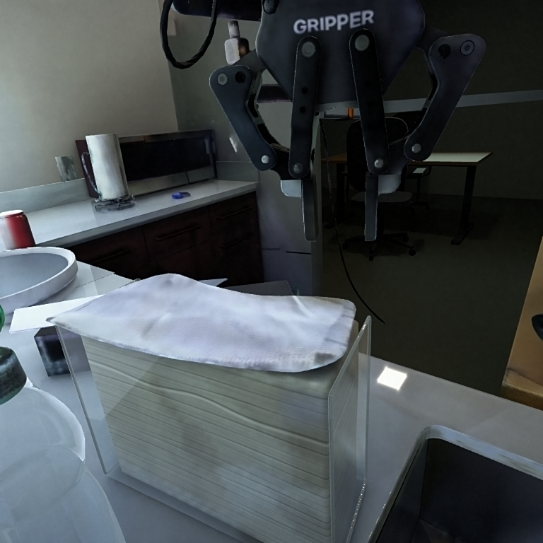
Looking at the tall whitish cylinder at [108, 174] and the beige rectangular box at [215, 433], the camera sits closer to the beige rectangular box.
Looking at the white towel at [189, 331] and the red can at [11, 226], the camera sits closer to the white towel.
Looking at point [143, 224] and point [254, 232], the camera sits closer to point [143, 224].
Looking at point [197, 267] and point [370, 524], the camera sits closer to point [370, 524].
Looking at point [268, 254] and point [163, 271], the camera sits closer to point [163, 271].
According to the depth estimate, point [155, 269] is one hundred fifty-nine centimetres from the camera.
